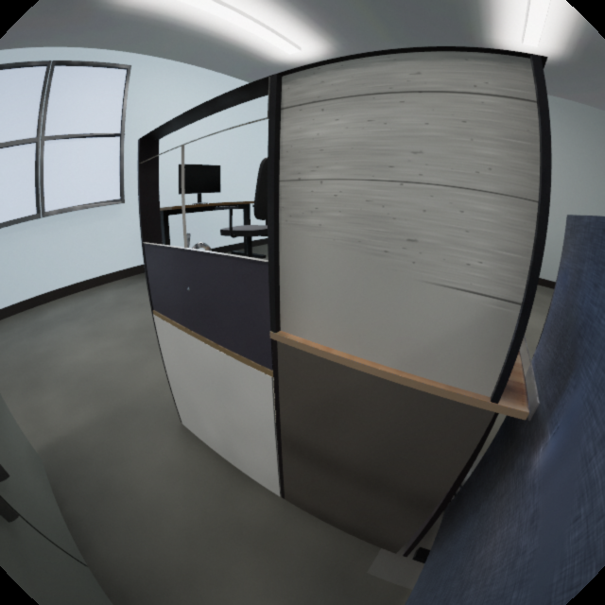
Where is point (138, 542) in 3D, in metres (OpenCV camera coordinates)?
(-0.415, 0.606, 0.421)

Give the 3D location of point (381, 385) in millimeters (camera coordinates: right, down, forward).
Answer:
(105, 110, 347)

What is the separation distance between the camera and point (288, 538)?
1.659ft

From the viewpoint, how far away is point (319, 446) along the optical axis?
45.9 centimetres

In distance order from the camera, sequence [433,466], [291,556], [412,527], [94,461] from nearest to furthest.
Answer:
[433,466], [412,527], [291,556], [94,461]

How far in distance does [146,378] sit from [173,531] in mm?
752

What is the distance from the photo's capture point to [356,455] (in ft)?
1.35

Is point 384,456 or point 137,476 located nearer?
point 384,456

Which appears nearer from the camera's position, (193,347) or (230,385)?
(230,385)

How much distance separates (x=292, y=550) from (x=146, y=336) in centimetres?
138.5

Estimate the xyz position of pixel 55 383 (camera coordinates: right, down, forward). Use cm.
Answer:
(-121.1, 39.6, 92.9)

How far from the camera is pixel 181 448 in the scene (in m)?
0.76

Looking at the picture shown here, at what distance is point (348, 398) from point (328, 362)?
63 mm

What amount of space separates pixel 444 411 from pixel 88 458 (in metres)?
1.03

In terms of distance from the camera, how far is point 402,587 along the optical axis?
35.4 cm

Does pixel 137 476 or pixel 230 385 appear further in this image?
pixel 137 476

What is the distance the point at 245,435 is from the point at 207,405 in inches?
5.53

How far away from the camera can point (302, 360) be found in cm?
41.7

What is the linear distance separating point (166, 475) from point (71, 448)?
41.1 cm

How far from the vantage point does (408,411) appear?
1.093 feet

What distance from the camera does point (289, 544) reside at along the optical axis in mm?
488

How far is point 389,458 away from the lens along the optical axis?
37.4 centimetres

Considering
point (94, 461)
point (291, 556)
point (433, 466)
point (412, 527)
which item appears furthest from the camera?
point (94, 461)
